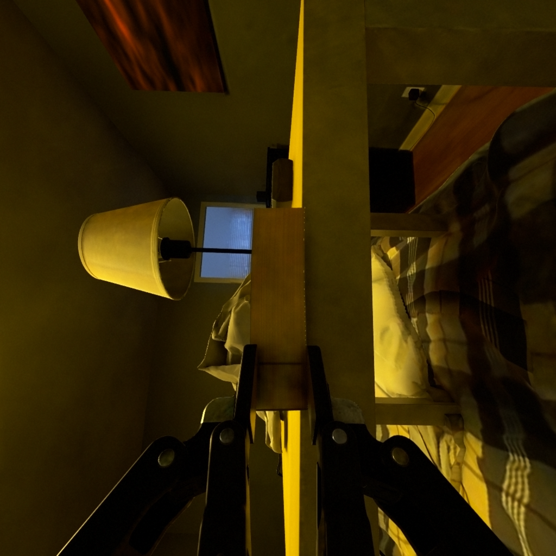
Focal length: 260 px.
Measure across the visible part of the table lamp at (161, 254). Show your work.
True span ≈ 22.1 cm
Edge pixels: (151, 293), (177, 197)
Span in pixels = √((177 − 151)² + (293 − 197)²) = 99 px
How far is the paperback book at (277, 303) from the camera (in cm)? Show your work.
True span ≈ 10.5 cm
Edge pixels: (277, 207), (279, 410)
Span in pixels = √((279 − 277)² + (410 − 207)²) = 203 px
Depth = focal length × true span / span in pixels = 260 × 10.5 / 203 = 13.4 cm
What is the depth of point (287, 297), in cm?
13.5
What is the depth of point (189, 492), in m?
0.087
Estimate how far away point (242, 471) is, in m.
0.079
